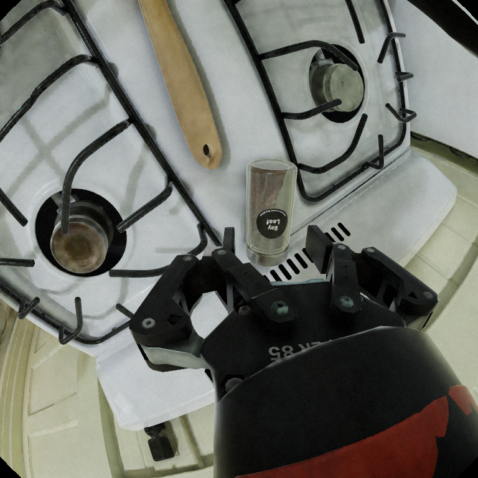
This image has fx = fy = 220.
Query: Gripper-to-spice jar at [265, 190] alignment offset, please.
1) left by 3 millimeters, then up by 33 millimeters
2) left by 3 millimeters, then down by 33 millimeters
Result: 1)
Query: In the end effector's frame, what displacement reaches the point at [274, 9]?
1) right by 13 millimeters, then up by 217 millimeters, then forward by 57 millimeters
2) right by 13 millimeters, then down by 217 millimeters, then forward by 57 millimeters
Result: 1)
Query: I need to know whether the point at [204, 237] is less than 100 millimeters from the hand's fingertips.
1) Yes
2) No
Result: 1)
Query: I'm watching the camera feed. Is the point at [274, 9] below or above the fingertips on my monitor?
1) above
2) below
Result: 1)
